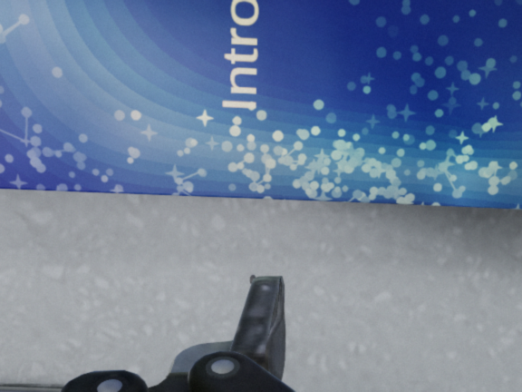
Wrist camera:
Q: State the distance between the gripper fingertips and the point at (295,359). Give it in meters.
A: 0.100 m
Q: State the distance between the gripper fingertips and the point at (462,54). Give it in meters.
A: 0.067 m
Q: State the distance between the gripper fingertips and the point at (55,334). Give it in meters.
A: 0.158 m
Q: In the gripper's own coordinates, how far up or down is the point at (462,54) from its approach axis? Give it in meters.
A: up by 0.060 m
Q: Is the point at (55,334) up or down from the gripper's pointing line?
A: down
